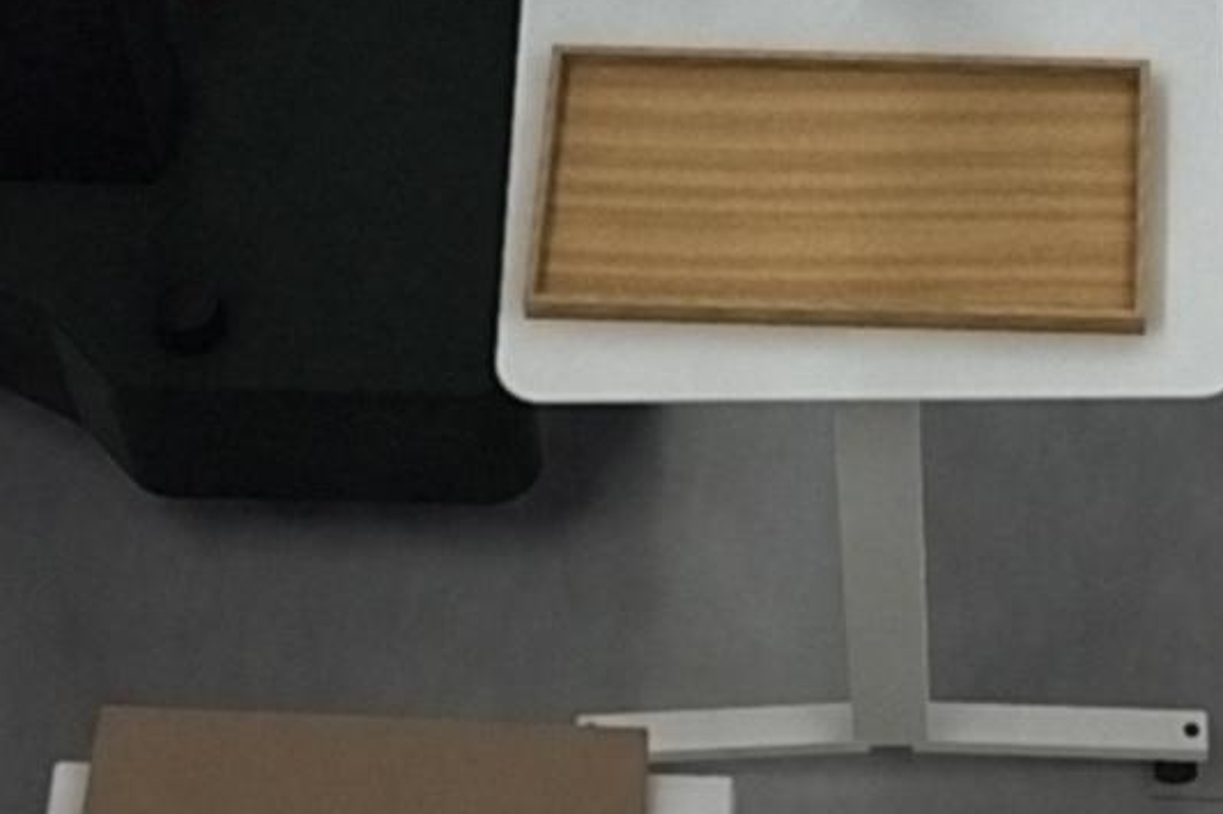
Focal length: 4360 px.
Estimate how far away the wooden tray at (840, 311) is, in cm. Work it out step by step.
True size: about 49.2 cm
Edge pixels: (522, 303), (1135, 319)
Size in pixels = sqrt((1135 - 522)^2 + (319 - 303)^2) = 613 px
Distance from the camera = focal length * true size / size in pixels = 4360 * 49.2 / 613 = 349.9 cm
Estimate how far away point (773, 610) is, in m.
4.267
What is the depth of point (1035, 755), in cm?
417.7
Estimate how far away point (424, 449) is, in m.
4.095
